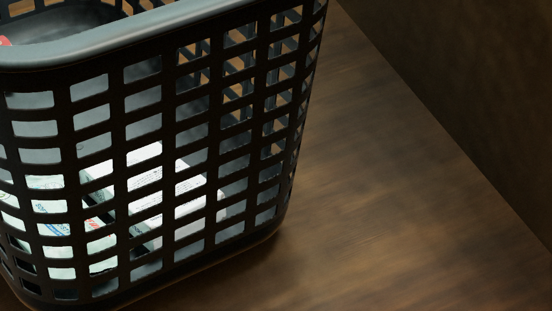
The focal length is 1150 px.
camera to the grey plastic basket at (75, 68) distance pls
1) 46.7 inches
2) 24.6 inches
2
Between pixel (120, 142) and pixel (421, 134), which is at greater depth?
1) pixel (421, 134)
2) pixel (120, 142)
1
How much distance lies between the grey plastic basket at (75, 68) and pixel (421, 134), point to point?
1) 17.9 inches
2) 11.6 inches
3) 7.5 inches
1
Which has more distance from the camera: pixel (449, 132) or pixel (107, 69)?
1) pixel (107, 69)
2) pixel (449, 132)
2
